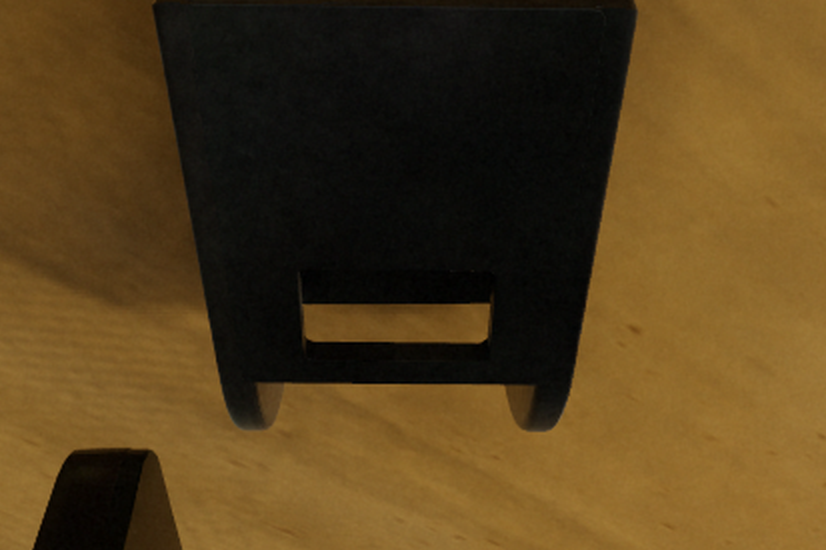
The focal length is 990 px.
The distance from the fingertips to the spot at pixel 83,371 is 4.6 inches.
